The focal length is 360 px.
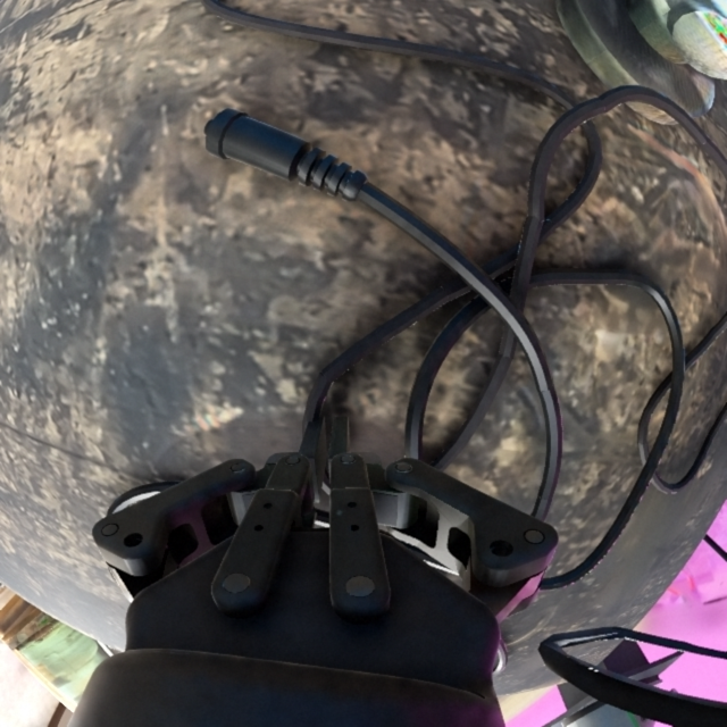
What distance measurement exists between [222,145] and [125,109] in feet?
0.259

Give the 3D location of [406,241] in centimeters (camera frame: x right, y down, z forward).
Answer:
(1.8, -5.1, 14.3)

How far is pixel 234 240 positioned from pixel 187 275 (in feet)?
0.090

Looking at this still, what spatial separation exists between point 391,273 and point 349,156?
0.054 m

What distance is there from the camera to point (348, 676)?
30mm

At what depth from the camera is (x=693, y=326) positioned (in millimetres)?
154

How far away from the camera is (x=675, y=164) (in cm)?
12.7

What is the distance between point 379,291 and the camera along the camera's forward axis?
149 mm

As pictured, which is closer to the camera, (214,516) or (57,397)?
(214,516)

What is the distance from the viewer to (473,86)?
12.2 centimetres

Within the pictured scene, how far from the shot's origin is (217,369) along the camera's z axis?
157mm

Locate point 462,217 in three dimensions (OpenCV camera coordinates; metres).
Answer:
(0.043, -0.063, 0.140)

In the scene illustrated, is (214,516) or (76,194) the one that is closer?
(214,516)

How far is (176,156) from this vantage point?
0.422ft

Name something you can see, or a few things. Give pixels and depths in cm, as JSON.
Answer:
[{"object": "black cable", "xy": [281, 144], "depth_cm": 11.1}]

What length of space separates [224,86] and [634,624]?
0.593 m

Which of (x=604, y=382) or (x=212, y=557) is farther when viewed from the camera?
(x=604, y=382)

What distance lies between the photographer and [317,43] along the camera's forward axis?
0.115 m
